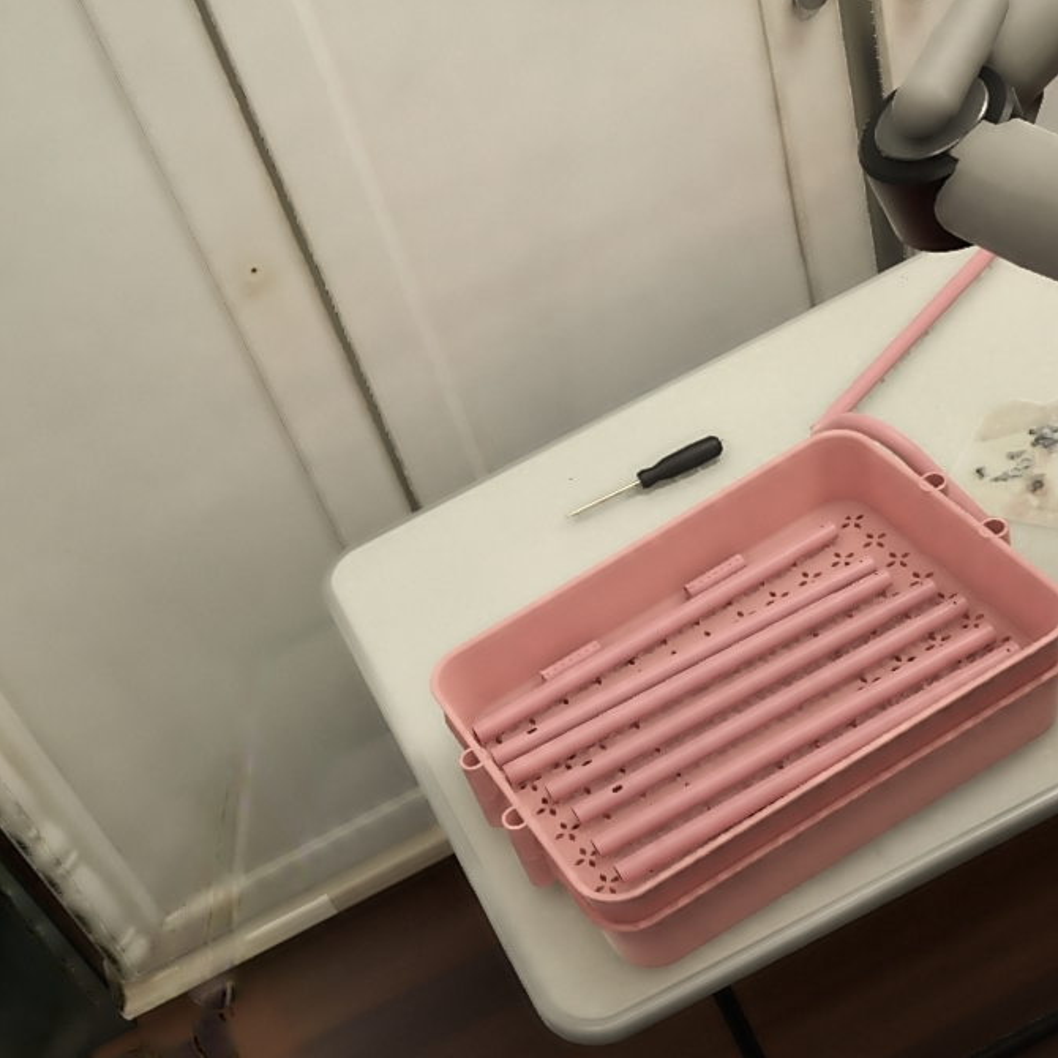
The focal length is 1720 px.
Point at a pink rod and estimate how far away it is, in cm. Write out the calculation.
Pixel: (682, 719)
Opposite edges: (548, 794), (934, 585)
Span in the image = sqrt((934 - 548)^2 + (794 - 585)^2) = 439 px
Actual span: about 33.5 cm
Depth = focal length * actual span / span in the image = 1720 * 33.5 / 439 = 131.3 cm
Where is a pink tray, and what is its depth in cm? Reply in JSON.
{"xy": [905, 779], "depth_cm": 120.9}
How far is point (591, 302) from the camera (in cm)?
172.0
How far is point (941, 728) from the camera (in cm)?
119.3
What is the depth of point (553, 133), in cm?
158.9
